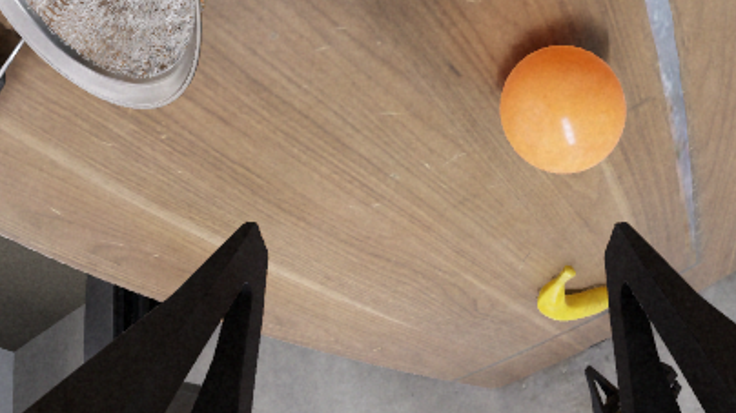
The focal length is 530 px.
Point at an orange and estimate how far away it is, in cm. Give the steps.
Position in the image: (540, 104)
Edge pixels: (517, 63), (608, 154)
Apparent size = √((608 − 517)² + (154 − 63)²) = 129 px
True size ≈ 7.2 cm
Depth = focal length × true size ÷ apparent size = 530 × 7.2 ÷ 129 = 29.6 cm
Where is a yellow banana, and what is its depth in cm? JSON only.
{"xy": [587, 301], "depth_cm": 67.0}
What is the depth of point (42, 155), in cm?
25.4
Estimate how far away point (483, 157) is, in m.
0.383
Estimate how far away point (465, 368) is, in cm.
85.0
